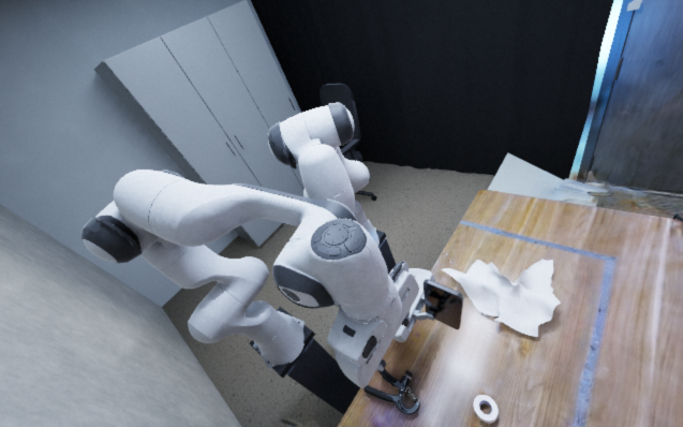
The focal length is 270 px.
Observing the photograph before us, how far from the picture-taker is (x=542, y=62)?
1.685m

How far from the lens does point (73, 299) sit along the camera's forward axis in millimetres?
1451

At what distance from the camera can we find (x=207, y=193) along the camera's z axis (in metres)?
0.449

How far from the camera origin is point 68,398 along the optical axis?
84.6cm

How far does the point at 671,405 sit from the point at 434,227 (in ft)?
5.610

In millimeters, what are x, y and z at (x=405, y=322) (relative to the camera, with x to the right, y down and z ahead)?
(122, 209, 514)

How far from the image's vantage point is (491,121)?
212.3 cm

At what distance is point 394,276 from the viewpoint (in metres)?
0.459

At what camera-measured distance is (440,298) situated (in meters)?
0.589

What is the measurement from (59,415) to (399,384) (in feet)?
3.194

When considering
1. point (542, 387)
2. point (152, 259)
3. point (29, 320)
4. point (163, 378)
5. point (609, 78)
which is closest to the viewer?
point (152, 259)

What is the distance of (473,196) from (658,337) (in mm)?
1794

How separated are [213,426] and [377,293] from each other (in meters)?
1.620

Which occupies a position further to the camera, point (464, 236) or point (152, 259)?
point (464, 236)

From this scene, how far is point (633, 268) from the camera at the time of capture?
77.2cm

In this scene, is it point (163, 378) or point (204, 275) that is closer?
point (204, 275)

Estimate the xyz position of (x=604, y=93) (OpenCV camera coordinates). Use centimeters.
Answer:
(159.2, -72.3, 163.5)
